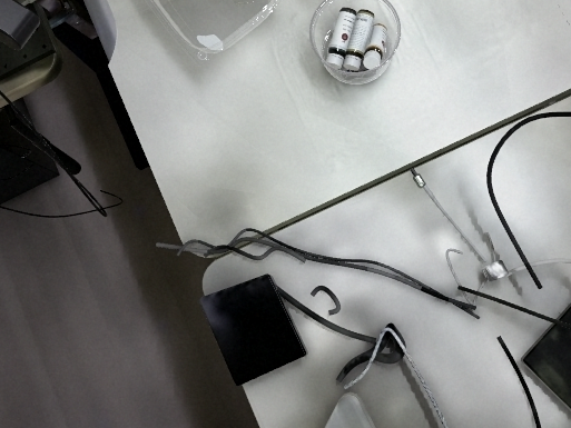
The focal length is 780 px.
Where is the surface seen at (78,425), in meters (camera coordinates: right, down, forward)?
(-0.460, 0.470, 1.760)

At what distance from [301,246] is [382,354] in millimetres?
173

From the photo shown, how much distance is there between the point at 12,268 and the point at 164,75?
938 millimetres

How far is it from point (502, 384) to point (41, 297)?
1.19m

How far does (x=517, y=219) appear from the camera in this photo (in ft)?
3.26

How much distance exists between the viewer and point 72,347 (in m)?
1.79

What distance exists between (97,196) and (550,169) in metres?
1.14

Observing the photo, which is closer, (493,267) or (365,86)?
(493,267)

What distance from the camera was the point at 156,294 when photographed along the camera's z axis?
5.843 ft

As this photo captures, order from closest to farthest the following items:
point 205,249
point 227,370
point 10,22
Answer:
point 10,22 < point 205,249 < point 227,370

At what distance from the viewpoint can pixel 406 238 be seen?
3.309 feet

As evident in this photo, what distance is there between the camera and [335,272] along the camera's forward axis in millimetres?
1014

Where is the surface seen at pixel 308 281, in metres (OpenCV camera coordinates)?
(0.030, 0.088, 1.017)

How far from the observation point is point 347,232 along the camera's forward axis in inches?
40.15

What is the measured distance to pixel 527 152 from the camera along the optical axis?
100.4 cm

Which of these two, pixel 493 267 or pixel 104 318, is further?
pixel 104 318

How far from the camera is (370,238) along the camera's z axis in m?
1.01
